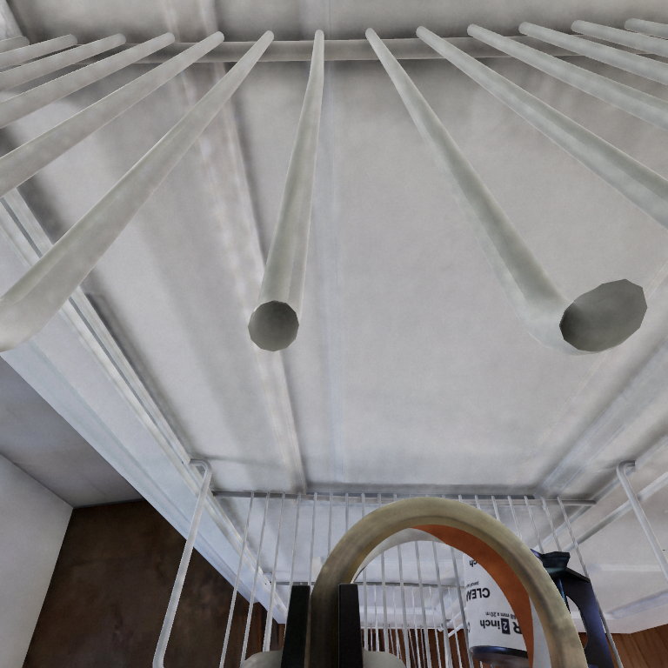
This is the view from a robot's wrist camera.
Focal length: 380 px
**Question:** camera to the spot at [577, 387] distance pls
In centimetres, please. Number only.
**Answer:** 21.8

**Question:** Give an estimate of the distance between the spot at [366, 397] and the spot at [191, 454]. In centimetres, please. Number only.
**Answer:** 14.2

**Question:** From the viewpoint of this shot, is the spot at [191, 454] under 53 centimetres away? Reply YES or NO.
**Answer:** YES.

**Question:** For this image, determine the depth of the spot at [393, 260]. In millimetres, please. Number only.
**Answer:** 157

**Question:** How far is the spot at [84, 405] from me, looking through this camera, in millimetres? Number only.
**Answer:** 309

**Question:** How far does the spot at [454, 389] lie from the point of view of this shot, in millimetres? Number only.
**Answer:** 219

